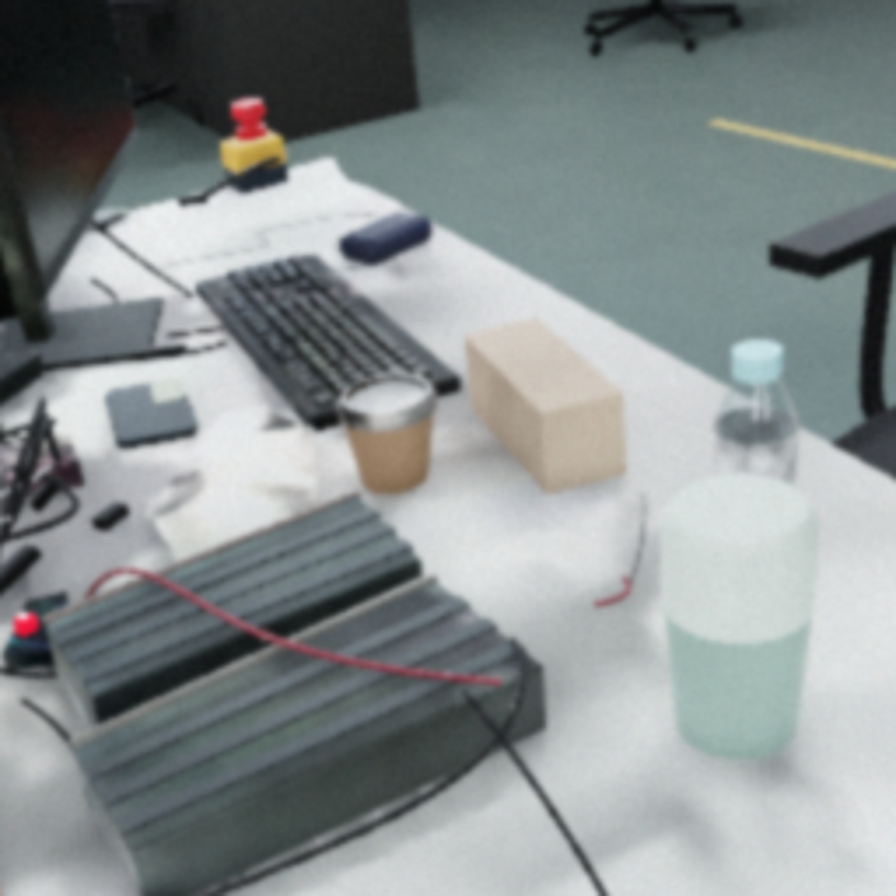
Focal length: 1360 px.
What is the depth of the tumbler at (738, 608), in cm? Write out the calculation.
True size: about 16.2 cm
Edges: (738, 473), (738, 759)
Size in pixels = 759 - 473 = 286 px
Distance from the camera = focal length * true size / size in pixels = 1360 * 16.2 / 286 = 77.0 cm
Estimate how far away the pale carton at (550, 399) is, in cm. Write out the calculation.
True size: about 10.2 cm
Edges: (500, 443), (591, 364)
Size in pixels = sqrt((591 - 500)^2 + (443 - 364)^2) = 121 px
Distance from the camera = focal length * true size / size in pixels = 1360 * 10.2 / 121 = 114.6 cm
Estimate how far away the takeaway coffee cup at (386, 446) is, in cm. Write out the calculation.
True size: about 10.0 cm
Edges: (386, 375), (386, 493)
Size in pixels = 493 - 375 = 118 px
Distance from the camera = focal length * true size / size in pixels = 1360 * 10.0 / 118 = 115.3 cm
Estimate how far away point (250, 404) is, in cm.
127.6
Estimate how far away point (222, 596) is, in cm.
89.5
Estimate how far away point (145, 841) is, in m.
0.706
